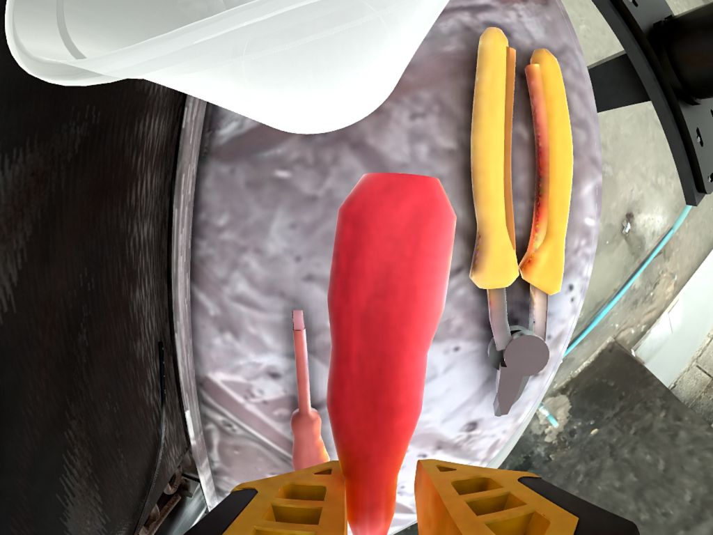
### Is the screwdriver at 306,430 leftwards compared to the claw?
yes

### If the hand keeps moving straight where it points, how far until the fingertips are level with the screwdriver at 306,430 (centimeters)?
About 7.9 centimeters along the axis.

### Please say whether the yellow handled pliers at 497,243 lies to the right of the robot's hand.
yes

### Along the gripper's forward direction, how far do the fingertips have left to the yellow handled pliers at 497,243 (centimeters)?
About 5.8 centimeters.

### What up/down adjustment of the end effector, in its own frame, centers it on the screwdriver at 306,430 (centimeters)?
Move the gripper 3.4 centimeters down.

